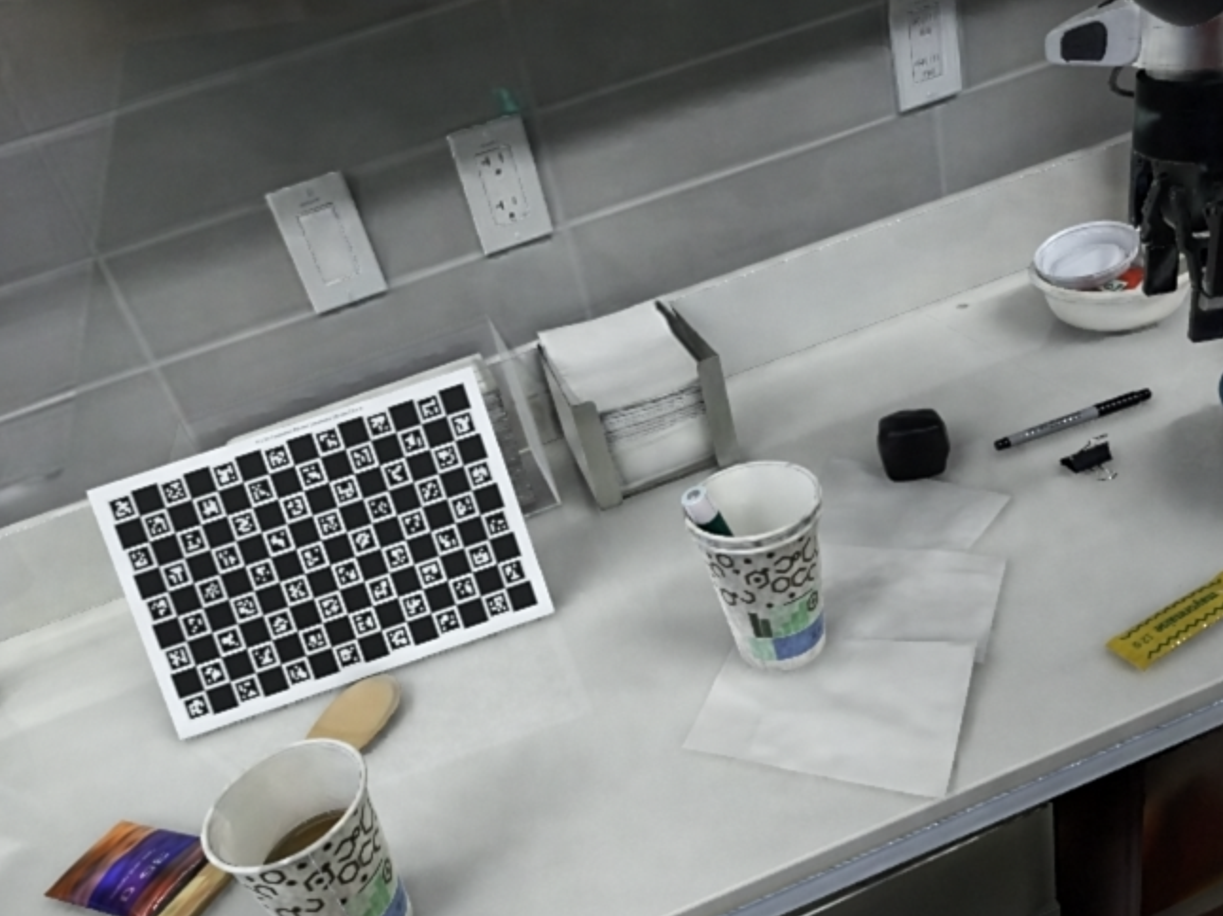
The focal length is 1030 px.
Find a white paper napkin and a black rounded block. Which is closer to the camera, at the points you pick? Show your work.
White paper napkin: pixel (869, 691), depth ≈ 65.9 cm
Black rounded block: pixel (922, 457), depth ≈ 83.0 cm
Depths: 65.9 < 83.0
Answer: white paper napkin
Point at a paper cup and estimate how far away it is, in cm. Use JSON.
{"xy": [782, 489], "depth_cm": 69.3}
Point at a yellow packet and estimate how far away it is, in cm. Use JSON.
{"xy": [1178, 621], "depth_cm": 63.7}
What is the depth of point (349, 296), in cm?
96.3
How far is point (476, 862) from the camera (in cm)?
62.8
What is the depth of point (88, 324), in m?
0.92
